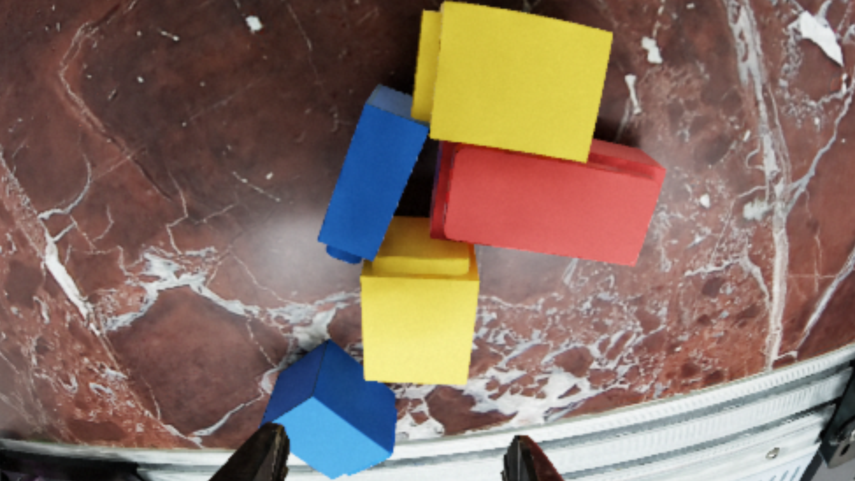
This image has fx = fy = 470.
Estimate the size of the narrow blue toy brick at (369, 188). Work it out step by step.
Physical size ~ 4.9 cm
Opposite edges: (342, 261), (405, 93)
Size in the image = sqrt((405 - 342)**2 + (261 - 93)**2) = 179 px
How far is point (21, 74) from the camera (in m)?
0.132
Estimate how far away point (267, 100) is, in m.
0.134
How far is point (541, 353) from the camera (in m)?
0.173
